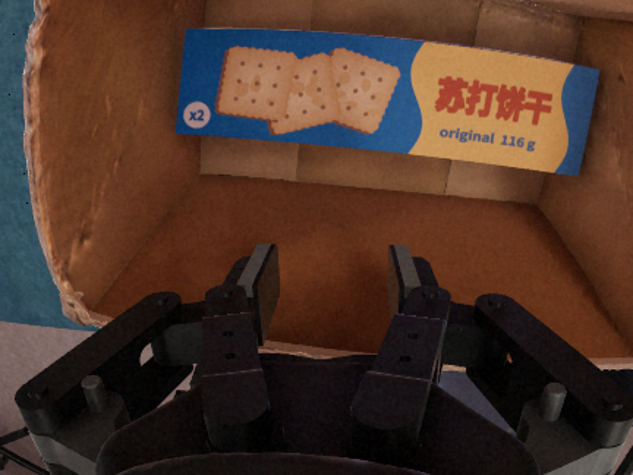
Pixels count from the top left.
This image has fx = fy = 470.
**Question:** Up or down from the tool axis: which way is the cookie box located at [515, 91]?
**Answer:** In gripper coordinates, pointing straight at the cookie box located at [515, 91] requires the gripper to move up.

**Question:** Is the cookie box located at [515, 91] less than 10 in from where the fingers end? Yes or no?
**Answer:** yes

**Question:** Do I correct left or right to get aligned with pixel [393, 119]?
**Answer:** To line up with pixel [393, 119], the gripper must shift right.

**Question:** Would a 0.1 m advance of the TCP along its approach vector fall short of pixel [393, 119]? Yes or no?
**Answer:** no

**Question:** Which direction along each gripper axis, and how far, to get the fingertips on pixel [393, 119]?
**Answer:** Using the gripper's own axes, the move from the fingertips to pixel [393, 119] is 1.1 in right, 1.8 in up and 3.1 in forward.

